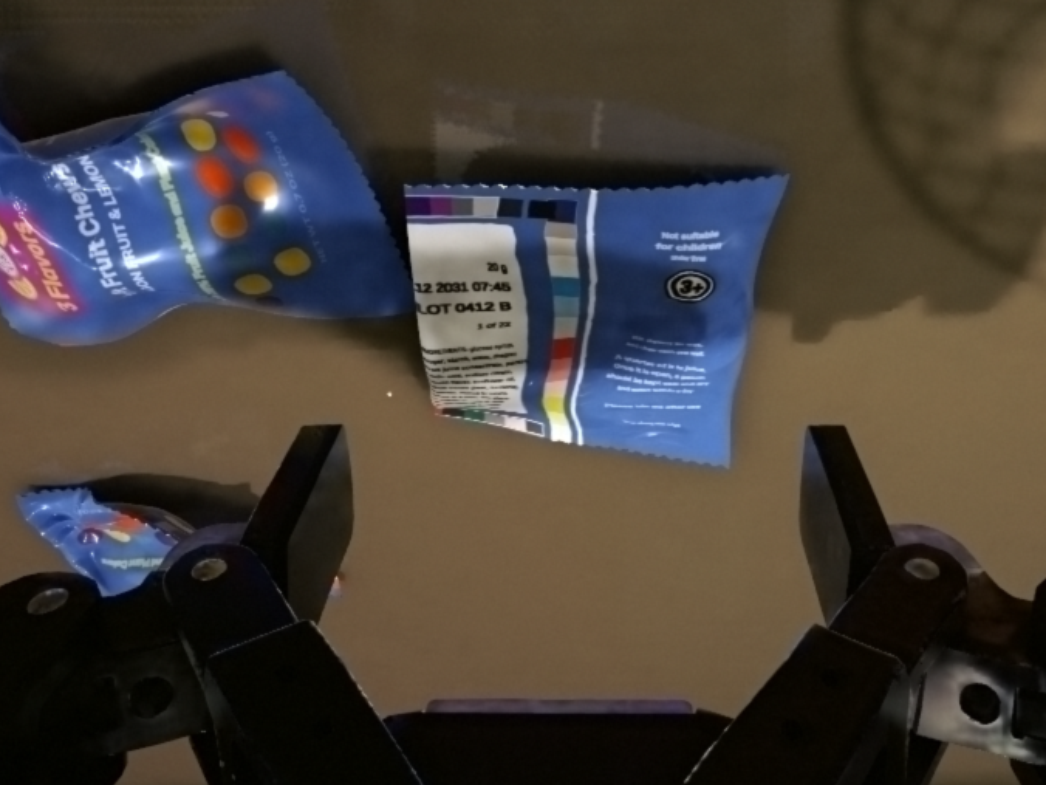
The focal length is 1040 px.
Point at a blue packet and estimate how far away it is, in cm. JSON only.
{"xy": [646, 294], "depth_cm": 20.3}
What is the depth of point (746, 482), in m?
0.263
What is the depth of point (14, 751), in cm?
11.3
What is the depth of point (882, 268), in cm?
21.1
